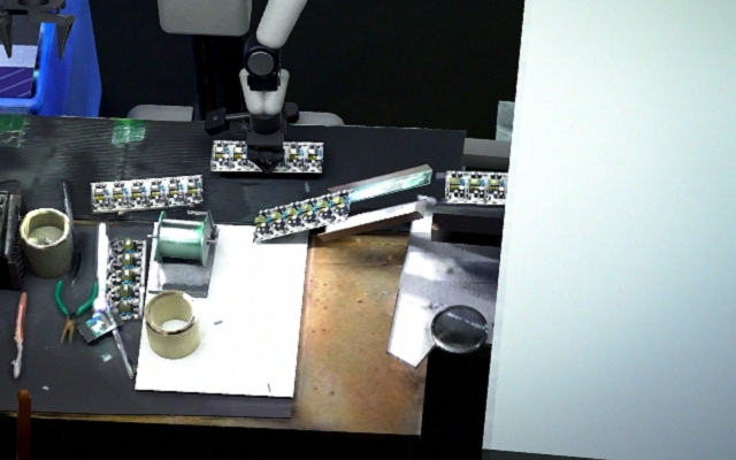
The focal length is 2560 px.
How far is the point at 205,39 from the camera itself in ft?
16.551

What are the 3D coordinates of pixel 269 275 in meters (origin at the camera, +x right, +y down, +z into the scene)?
(-0.174, 0.080, 4.522)

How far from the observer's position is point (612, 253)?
3.793 meters

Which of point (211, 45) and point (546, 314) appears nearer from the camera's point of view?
point (546, 314)

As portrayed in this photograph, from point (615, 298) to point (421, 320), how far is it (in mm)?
719

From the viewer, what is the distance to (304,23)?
5.871 metres

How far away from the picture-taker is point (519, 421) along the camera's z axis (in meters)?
3.624

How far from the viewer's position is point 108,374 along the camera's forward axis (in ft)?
14.480

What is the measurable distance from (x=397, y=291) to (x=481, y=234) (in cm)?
28.0

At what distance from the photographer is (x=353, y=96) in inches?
226.14

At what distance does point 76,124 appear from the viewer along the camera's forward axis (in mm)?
4737

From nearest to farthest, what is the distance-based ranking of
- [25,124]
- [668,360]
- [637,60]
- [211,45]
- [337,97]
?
[668,360] → [637,60] → [25,124] → [211,45] → [337,97]

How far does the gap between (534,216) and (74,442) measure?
5.540 feet

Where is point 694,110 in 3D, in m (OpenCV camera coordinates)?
(0.504, -0.184, 3.949)

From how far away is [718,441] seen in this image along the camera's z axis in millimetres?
3601

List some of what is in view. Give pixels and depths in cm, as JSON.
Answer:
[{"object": "metal rail", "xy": [415, 207], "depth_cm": 438.4}, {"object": "work mat", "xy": [85, 367], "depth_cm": 442.2}, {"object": "white circuit board strip", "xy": [283, 224], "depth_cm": 453.5}]

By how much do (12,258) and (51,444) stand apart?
2.800 feet

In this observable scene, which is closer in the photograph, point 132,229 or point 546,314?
point 546,314
